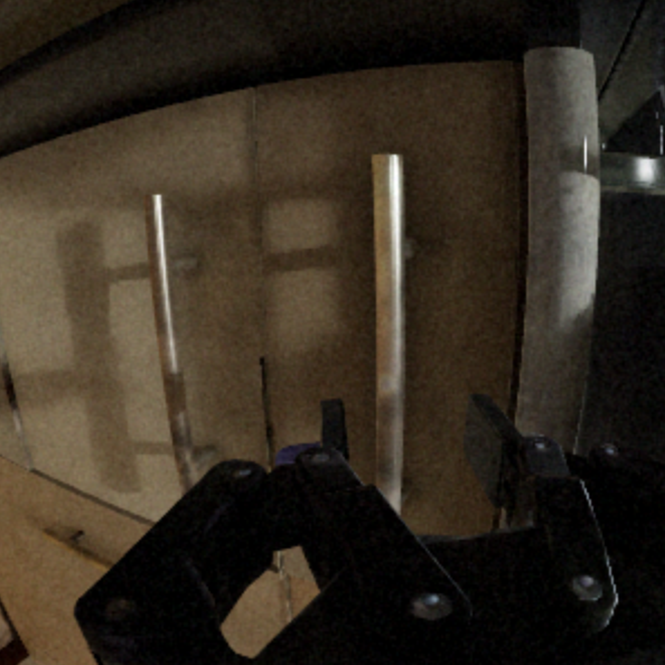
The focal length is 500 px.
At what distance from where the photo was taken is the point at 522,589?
0.073 m

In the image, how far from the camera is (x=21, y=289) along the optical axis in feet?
1.185

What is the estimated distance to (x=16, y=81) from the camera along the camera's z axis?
187 mm

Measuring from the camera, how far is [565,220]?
166mm

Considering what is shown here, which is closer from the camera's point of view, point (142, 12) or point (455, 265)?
point (142, 12)

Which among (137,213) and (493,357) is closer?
(493,357)

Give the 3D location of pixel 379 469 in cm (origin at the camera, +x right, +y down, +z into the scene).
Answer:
(2.1, 6.1, 22.1)

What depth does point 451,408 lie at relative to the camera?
233 millimetres

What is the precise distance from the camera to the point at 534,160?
0.560ft

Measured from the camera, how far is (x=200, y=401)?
303 mm

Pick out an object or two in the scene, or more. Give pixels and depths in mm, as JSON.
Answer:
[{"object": "drawer", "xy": [113, 404], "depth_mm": 342}]

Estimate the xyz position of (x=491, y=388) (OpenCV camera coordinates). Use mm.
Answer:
(73, 25, 222)

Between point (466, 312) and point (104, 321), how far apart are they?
241 mm

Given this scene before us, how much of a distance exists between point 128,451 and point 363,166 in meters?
0.266

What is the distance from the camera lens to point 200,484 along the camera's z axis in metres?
0.105

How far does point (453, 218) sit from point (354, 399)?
0.102 metres

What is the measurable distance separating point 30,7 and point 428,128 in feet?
0.550

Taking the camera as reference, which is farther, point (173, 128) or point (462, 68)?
point (173, 128)
